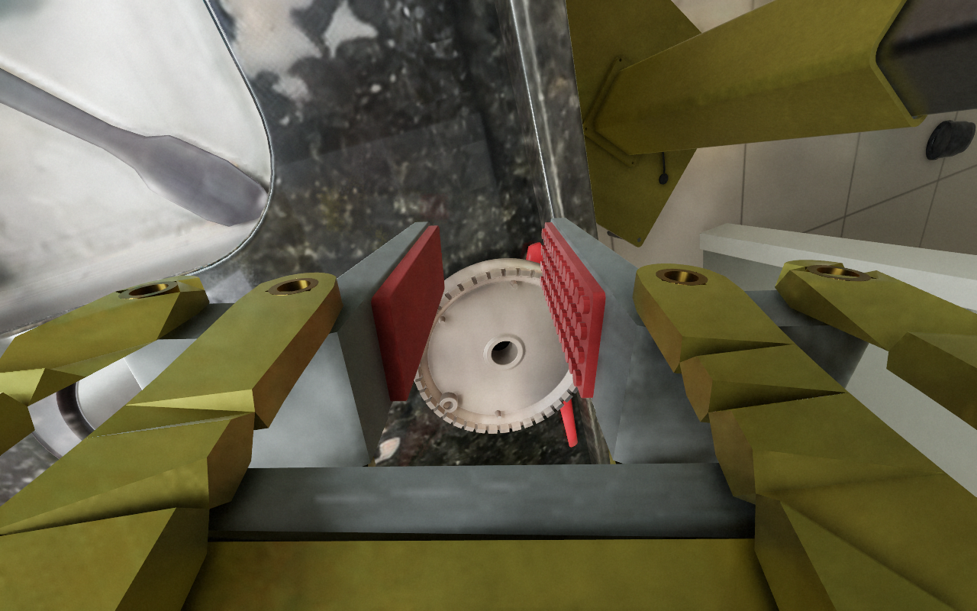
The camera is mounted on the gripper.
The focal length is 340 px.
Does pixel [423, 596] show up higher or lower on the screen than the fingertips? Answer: lower
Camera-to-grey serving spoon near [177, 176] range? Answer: about 0.238 m
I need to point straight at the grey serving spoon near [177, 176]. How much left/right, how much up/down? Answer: left: 0.222 m / up: 0.012 m
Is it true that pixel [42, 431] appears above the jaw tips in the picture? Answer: no
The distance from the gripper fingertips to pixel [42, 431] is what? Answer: about 0.231 m
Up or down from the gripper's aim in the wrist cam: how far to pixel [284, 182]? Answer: up: 0.016 m
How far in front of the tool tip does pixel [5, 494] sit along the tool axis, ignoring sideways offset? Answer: about 0.008 m
